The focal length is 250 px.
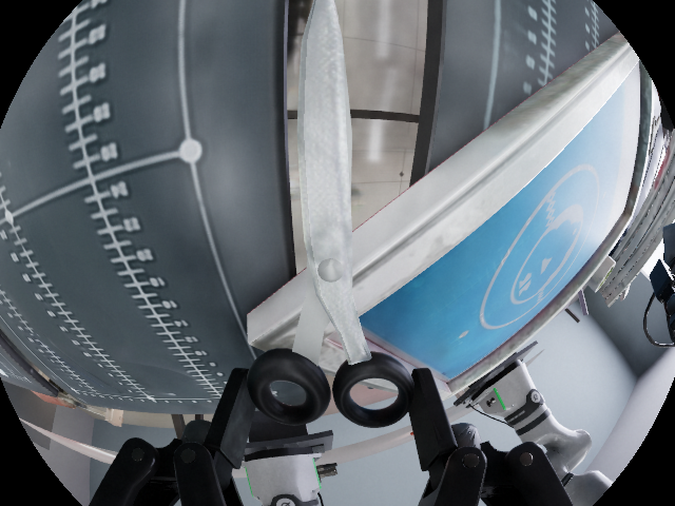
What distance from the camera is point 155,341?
150 millimetres

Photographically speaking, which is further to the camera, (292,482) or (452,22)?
(292,482)

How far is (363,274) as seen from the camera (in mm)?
122

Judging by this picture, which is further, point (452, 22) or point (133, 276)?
point (133, 276)

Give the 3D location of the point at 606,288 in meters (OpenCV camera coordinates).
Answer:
(0.823, 0.108, 0.426)

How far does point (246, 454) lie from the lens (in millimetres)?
389

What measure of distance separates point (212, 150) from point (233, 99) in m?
0.024

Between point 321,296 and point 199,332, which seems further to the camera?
point 199,332

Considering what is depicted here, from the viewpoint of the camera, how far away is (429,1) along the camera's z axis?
0.077 metres

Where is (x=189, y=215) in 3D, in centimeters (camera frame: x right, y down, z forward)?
(-7.3, -1.9, 10.7)

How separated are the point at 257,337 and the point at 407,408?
0.300 feet

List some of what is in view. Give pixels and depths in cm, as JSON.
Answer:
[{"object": "black handled scissors", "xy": [302, 366], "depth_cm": 7.7}]

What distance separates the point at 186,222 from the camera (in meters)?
0.108

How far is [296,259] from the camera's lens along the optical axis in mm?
1173

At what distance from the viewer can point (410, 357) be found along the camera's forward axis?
0.266m

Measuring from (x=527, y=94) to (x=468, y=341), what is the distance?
11.95 inches

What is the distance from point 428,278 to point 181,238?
0.556 ft

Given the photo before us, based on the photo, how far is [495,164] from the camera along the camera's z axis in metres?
0.103
